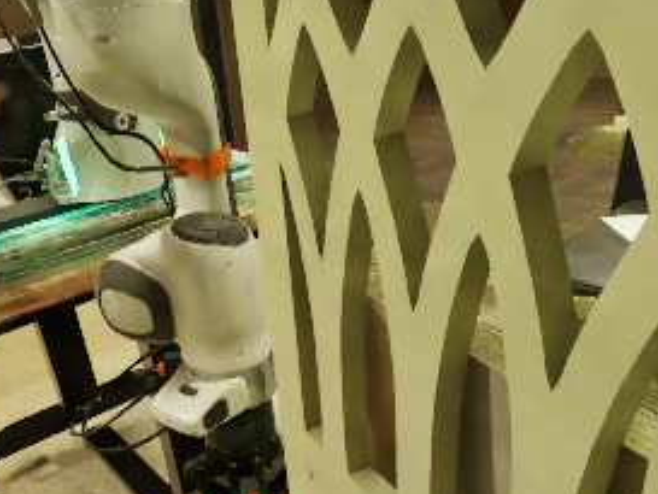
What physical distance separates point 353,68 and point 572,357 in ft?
0.359

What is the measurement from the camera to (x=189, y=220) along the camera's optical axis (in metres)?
0.626

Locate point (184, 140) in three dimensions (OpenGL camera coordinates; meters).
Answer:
(-0.142, 0.097, -0.690)

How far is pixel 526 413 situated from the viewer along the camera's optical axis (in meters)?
0.193

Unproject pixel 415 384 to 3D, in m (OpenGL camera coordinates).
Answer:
(0.028, -0.047, -0.238)

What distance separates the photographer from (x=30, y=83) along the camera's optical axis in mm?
1067

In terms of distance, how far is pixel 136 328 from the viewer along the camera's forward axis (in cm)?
64.5

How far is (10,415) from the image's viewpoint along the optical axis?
1.855 metres

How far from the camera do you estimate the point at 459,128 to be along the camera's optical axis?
7.62 inches

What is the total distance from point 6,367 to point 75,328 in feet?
2.440

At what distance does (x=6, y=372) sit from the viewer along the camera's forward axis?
2.104 meters

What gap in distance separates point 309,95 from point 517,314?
0.127m

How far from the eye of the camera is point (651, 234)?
0.150 meters

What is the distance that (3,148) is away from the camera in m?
1.088

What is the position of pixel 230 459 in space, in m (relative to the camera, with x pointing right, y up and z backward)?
(-0.104, -0.222, -0.701)

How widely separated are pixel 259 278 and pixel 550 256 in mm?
463
